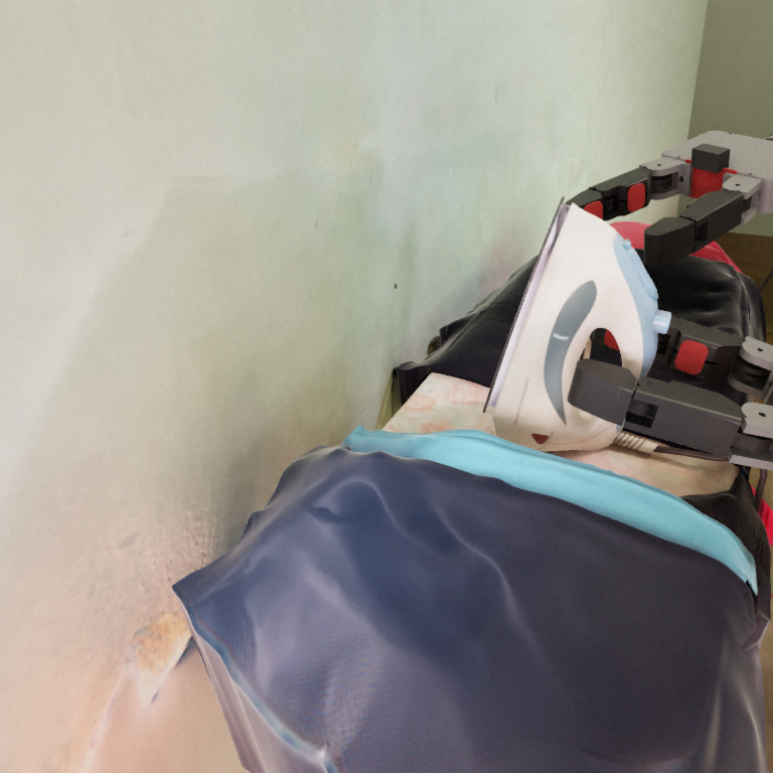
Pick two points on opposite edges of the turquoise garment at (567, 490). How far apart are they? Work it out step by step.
Actual span ~ 32.1 cm
Edges: (403, 432), (753, 557)
Apparent span = sqrt((753 - 403)**2 + (557 - 432)**2) = 372 px
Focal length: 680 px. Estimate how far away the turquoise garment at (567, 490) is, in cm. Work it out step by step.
Distance = focal length * actual span / apparent span = 680 * 32.1 / 372 = 58.7 cm
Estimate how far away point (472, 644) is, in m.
0.453
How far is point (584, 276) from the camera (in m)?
0.596
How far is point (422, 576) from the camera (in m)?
0.487
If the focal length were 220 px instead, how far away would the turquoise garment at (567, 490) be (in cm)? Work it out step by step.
Distance = focal length * actual span / apparent span = 220 * 32.1 / 372 = 19.0 cm
